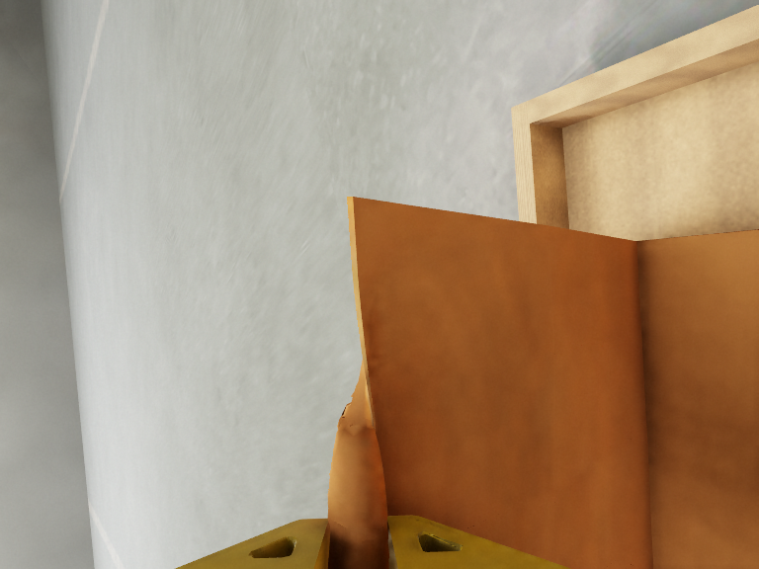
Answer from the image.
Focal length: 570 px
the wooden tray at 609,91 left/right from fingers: Right by 7.5 centimeters.
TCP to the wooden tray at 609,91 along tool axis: 10.8 centimeters.
